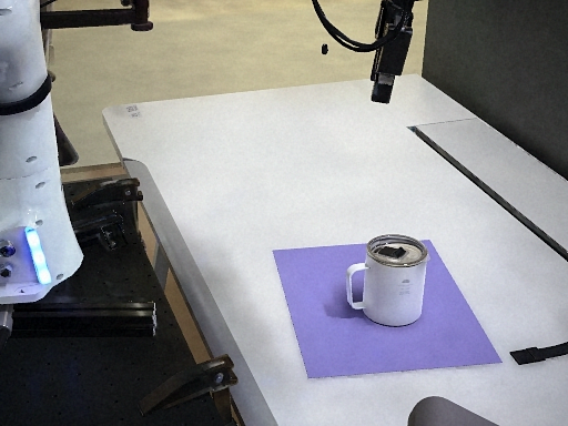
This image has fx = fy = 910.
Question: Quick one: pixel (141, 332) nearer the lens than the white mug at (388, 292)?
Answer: Yes.

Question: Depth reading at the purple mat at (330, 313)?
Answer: 1.30 meters.

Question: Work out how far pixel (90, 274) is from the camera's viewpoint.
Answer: 1.20 meters.

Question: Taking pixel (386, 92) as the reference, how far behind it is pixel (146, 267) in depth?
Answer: 0.18 meters.

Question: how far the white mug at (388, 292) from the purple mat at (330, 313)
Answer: 0.10 meters.

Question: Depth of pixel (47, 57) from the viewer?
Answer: 2.49 meters.

